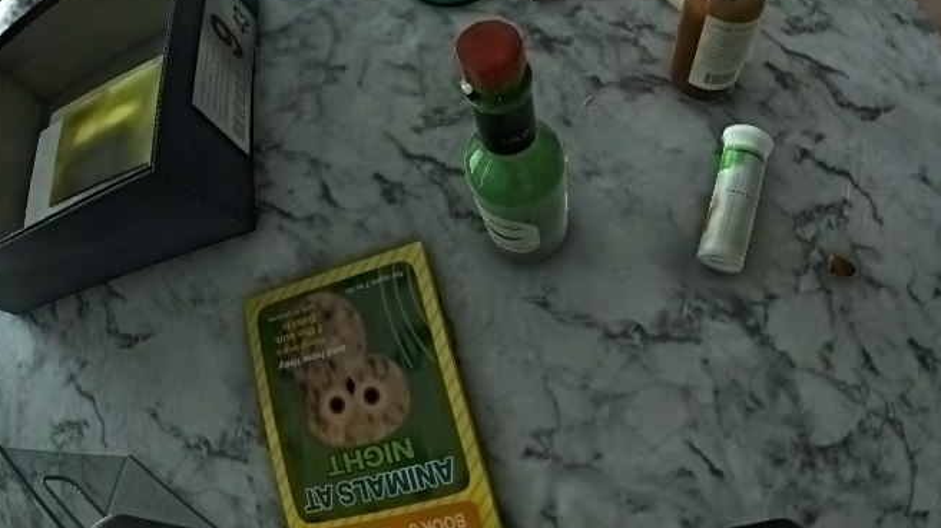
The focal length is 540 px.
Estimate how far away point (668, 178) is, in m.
0.33
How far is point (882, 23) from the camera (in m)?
0.34
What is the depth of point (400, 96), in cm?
38.3
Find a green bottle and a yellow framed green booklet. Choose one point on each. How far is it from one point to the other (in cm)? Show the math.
Green bottle: at (530, 196), depth ≈ 24.1 cm
Yellow framed green booklet: at (344, 384), depth ≈ 31.5 cm
Gap in the image plane ≈ 14.8 cm
Depth gap = 31.5 − 24.1 = 7.4 cm
Distance = √(gap in the image plane² + depth gap²) = √(14.8² + 7.4²) = 16.5 cm
